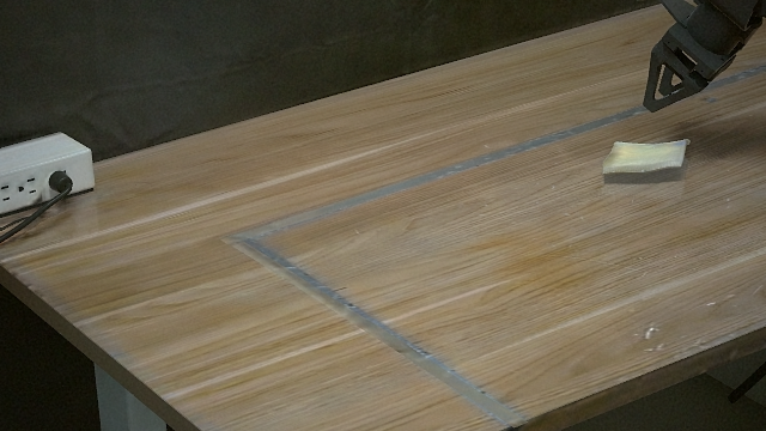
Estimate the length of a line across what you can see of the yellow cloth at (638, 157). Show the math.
Actual size ≈ 8.5 cm
Edges: (604, 159), (684, 155)
Size in the image = sqrt((684 - 604)^2 + (159 - 155)^2) = 80 px
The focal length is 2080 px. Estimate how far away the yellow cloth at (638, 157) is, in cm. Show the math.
Depth = focal length * actual size / size in the image = 2080 * 8.5 / 80 = 221.0 cm
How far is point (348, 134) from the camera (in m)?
2.33
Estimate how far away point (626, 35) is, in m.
2.59
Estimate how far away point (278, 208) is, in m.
2.15
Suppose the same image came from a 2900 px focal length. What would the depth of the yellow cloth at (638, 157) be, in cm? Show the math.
Depth = focal length * actual size / size in the image = 2900 * 8.5 / 80 = 308.1 cm
